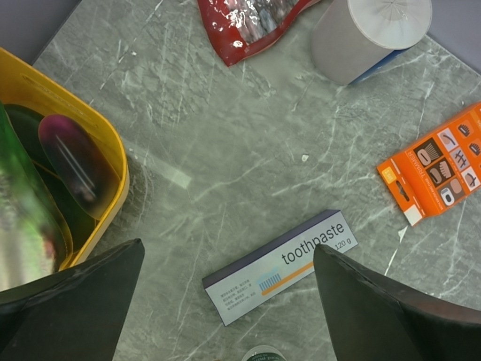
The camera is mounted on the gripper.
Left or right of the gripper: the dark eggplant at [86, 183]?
left
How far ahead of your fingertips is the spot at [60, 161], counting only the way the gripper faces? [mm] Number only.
122
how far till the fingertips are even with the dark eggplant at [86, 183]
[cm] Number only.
11.0
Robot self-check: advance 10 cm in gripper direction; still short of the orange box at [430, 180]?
yes
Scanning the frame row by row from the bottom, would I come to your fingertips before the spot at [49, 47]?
yes
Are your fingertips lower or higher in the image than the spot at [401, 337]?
higher
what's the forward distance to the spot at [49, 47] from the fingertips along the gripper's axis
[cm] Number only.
28.6
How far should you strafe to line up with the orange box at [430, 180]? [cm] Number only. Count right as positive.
26.8
